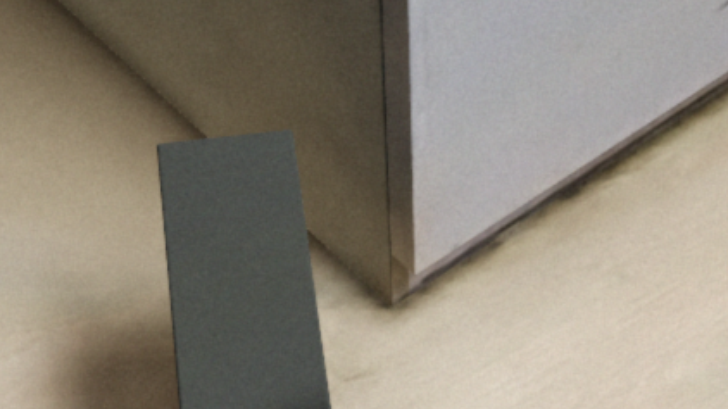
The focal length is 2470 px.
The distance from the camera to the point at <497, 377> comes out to 1.23 metres.
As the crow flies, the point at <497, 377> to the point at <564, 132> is 0.13 metres.
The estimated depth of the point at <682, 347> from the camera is 1.24 metres.
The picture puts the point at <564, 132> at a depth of 1.23 metres.
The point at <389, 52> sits 1.12 metres from the camera.
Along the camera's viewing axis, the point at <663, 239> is 1.28 metres out.
